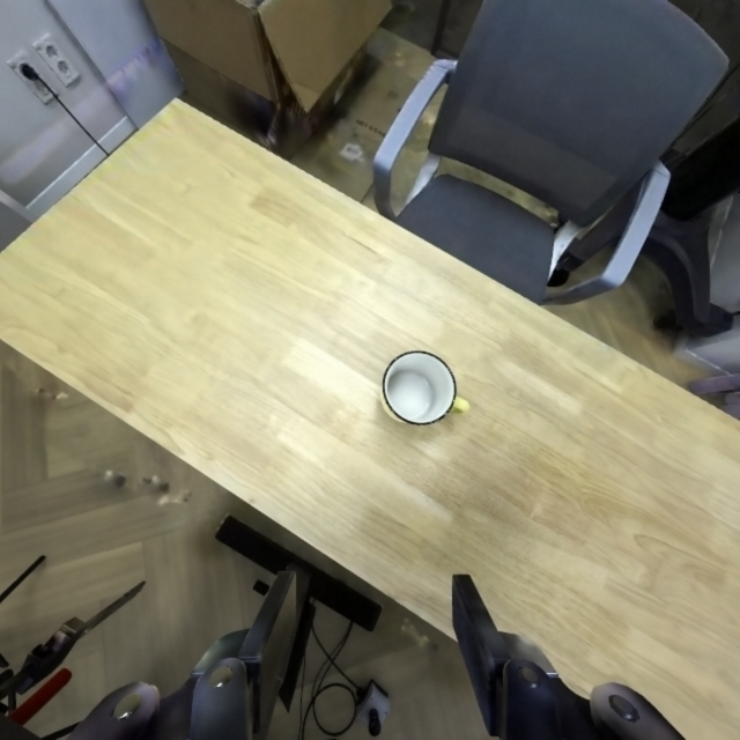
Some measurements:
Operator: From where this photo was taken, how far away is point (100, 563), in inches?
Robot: About 37.5 inches.
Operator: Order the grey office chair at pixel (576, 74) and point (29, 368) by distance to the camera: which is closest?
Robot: The grey office chair at pixel (576, 74).
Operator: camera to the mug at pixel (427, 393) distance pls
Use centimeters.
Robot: About 44.1 centimeters.
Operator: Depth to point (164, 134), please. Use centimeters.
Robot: About 52.6 centimeters.
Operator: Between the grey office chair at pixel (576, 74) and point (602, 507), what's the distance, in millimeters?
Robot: About 824 millimeters.
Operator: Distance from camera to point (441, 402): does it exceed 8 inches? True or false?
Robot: True.
